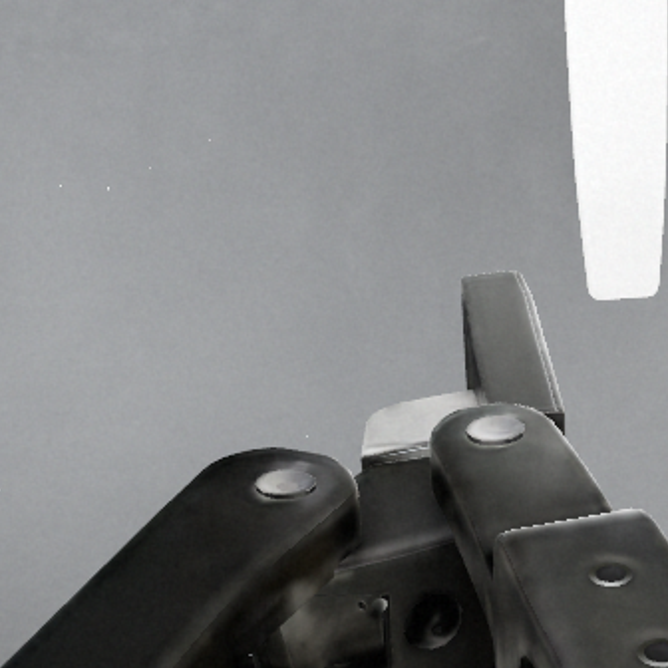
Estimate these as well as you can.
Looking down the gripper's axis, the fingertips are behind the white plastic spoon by 28 mm.
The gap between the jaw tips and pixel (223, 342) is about 169 mm.
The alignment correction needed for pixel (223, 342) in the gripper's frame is 65 mm to the left and 61 mm down.
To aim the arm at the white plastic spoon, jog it 1 mm to the left and 35 mm up.
